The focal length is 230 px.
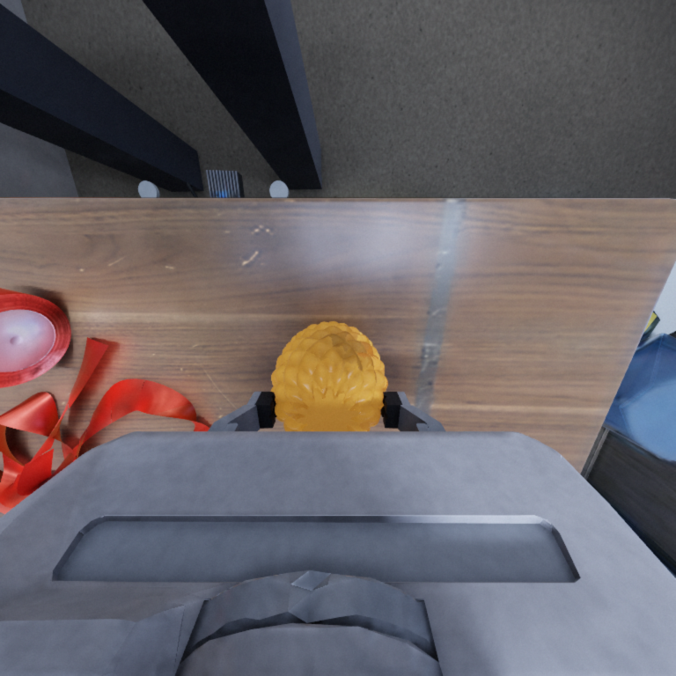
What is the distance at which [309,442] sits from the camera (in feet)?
0.33

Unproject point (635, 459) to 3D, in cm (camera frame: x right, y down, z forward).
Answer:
(149.0, 61.0, 115.5)

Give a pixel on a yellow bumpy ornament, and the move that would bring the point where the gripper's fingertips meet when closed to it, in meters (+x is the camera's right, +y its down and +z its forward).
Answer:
(317, 389), offset (-0.006, -0.012, -0.027)

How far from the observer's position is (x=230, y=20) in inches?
11.37

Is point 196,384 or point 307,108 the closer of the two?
point 196,384

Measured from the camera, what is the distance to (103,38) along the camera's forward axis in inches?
32.77

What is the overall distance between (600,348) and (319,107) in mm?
1145

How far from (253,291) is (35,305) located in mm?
204

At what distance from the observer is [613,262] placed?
0.725 ft

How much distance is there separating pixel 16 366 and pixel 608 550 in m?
0.41

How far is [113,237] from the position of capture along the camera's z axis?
0.23 metres

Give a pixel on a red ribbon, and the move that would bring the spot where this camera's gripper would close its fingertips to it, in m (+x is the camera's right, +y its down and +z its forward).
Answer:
(33, 474), offset (-0.352, 0.119, 0.111)

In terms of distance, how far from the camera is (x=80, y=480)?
83 millimetres

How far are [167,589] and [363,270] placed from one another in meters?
0.23

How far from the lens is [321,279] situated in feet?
0.76

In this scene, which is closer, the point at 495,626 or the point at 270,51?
the point at 495,626

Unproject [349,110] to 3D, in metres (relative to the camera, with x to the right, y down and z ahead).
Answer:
(0.045, -0.866, 0.879)

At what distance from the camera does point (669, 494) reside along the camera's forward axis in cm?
103.7

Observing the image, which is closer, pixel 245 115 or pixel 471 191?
pixel 245 115
